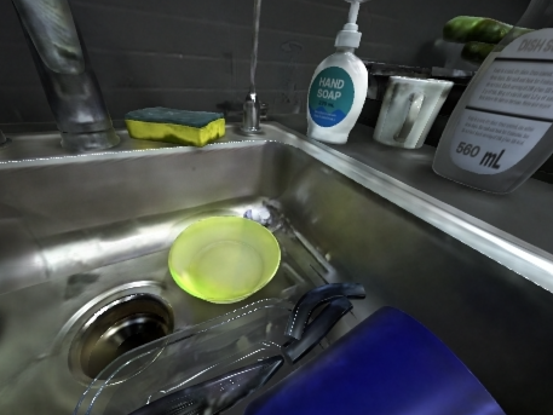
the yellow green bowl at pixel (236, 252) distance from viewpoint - 300 mm
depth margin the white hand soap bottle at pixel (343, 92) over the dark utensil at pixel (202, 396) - 176 mm
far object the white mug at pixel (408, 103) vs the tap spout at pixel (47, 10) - The white mug
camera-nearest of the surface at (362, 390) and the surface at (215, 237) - The surface at (362, 390)
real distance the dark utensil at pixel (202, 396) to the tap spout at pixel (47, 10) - 293 mm
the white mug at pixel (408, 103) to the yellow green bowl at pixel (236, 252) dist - 306 mm
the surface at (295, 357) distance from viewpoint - 147 mm
